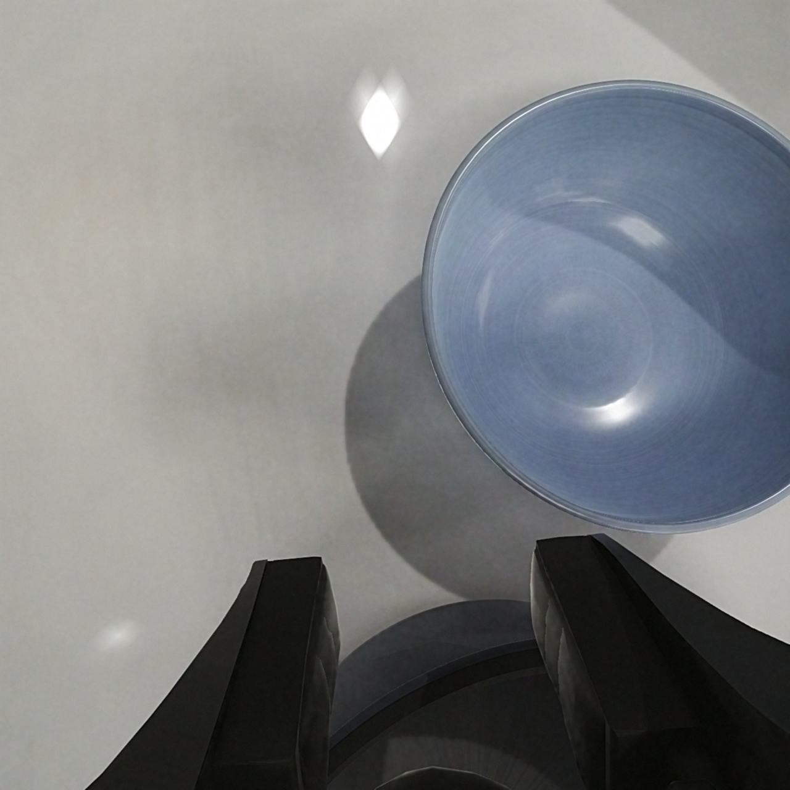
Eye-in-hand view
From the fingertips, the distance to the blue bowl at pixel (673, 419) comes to fourteen centimetres.
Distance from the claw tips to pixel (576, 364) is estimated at thirteen centimetres.
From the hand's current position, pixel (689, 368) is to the right.
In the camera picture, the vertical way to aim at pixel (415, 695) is down.
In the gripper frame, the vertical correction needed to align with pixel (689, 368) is one centimetre up.
